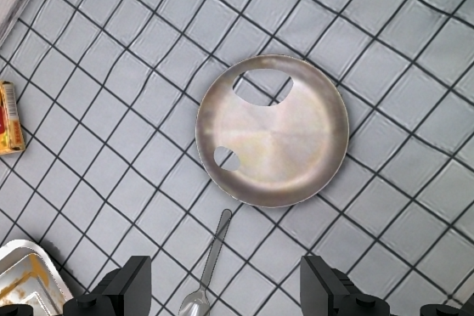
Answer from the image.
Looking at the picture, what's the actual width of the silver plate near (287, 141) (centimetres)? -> approximately 14.0 centimetres
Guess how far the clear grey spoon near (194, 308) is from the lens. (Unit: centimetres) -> approximately 37.1 centimetres
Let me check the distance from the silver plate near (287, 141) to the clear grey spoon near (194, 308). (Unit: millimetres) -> approximately 191 millimetres
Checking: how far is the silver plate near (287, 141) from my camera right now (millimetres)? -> approximately 345 millimetres
